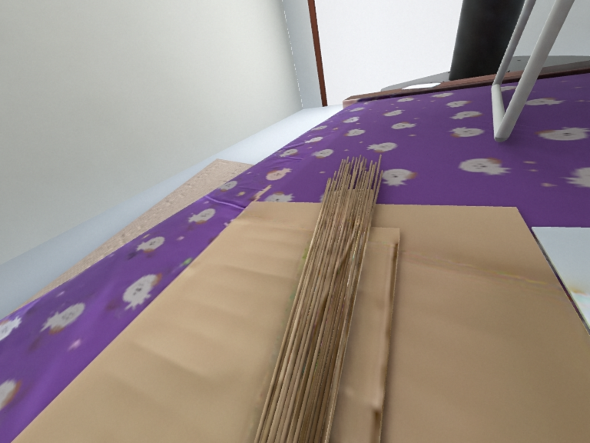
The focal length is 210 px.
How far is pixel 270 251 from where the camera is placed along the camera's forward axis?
0.218m

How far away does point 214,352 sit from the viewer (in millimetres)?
148

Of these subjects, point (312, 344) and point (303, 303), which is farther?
point (303, 303)

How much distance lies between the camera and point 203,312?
177 millimetres

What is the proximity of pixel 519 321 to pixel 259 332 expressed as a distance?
0.163 m

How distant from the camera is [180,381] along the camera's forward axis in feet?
0.454

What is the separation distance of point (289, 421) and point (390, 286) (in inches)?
4.05

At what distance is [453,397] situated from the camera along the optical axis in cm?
10.3

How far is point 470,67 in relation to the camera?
0.708 m

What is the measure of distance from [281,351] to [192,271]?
0.467 ft

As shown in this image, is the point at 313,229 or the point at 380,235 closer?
the point at 380,235

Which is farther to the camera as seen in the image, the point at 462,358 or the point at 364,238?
the point at 364,238

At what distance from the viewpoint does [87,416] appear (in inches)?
5.31

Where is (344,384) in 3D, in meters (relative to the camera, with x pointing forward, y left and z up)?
(0.114, -0.028, -0.091)

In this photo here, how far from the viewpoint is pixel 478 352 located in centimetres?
11.4

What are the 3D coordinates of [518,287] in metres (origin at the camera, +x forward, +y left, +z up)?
(0.134, -0.147, -0.043)

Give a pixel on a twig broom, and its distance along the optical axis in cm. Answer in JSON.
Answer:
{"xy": [330, 271], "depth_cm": 16.1}

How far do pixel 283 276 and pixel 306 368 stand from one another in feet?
0.270
